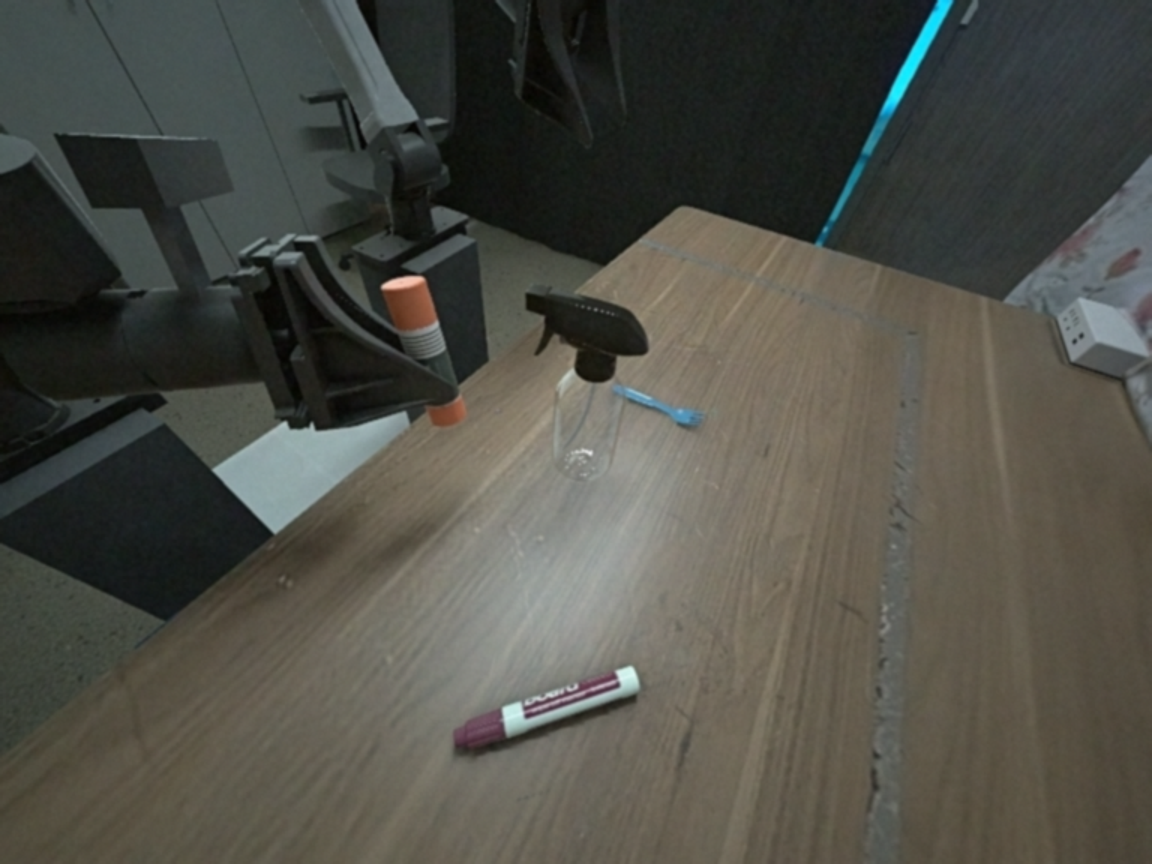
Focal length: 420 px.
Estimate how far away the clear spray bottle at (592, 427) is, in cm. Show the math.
Physical size ≈ 5.6 cm
Edge pixels: (553, 422), (619, 431)
Size in the image = √((619 - 553)² + (431 - 422)²) = 67 px
Distance from the camera = focal length · physical size / size in the image = 420 · 5.6 / 67 = 35.1 cm
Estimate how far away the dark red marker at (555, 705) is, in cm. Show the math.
Physical size ≈ 9.1 cm
Edge pixels: (504, 722), (637, 678)
Size in the image = √((637 - 504)² + (722 - 678)²) = 140 px
Distance from the camera = focal length · physical size / size in the image = 420 · 9.1 / 140 = 27.3 cm
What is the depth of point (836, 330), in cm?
61.9
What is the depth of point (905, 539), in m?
0.396
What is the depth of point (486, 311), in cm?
205.0
